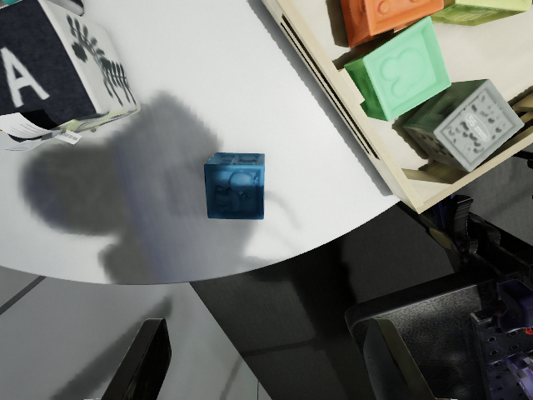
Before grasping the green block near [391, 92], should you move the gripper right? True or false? True.
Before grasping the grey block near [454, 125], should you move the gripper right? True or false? True.
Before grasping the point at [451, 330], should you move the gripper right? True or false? True.
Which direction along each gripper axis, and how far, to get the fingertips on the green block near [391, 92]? Right: 99 mm; up: 87 mm; forward: 142 mm.
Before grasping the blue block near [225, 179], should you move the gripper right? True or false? False.
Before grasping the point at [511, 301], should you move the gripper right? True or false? True.
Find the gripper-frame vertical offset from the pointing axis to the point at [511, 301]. Down: 113 mm.
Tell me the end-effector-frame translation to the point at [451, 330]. Right: 239 mm; down: 197 mm; forward: 168 mm.
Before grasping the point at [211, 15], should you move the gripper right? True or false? False.
